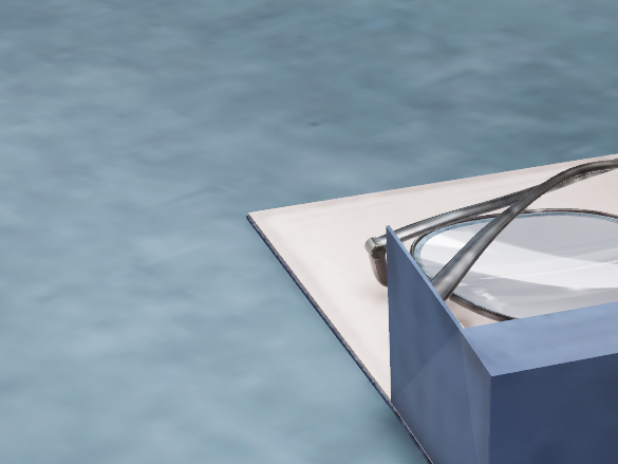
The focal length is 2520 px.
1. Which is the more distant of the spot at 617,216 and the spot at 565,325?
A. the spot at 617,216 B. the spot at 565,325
A
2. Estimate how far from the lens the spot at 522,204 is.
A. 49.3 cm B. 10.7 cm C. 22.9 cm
A
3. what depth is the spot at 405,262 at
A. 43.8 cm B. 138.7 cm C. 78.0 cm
A
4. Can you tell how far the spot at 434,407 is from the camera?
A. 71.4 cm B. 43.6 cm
B
